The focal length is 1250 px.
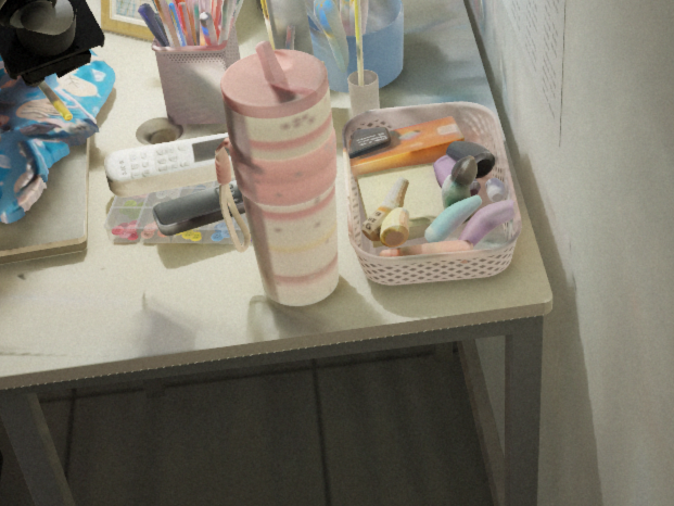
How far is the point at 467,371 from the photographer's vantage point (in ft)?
5.26

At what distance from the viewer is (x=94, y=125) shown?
131.8 centimetres

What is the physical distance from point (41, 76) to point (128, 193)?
0.15 m

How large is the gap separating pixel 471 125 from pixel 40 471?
54.9cm

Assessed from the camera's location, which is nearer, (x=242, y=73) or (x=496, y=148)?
(x=242, y=73)

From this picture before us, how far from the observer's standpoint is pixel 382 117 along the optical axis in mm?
1271

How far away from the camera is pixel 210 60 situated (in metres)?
1.29

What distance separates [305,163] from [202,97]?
355mm

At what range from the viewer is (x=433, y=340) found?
113.3cm

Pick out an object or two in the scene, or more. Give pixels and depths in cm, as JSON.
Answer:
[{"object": "black remote control", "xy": [206, 200], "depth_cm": 118.8}, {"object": "white air conditioner remote", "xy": [139, 163], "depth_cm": 122.5}, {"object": "closed grey laptop", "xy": [28, 238], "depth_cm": 119.1}]

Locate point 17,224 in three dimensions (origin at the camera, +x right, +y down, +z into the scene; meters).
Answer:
(-0.310, -0.028, 1.209)

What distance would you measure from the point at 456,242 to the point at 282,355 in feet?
0.61

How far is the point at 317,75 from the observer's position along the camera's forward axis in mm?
992

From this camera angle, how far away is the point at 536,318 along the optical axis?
1126 millimetres

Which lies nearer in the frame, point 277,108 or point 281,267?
point 277,108

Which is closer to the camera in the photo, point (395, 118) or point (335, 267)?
point (335, 267)

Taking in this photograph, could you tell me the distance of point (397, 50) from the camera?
136.0cm

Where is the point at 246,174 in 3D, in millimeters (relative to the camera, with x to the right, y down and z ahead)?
(-74, -64, 1016)
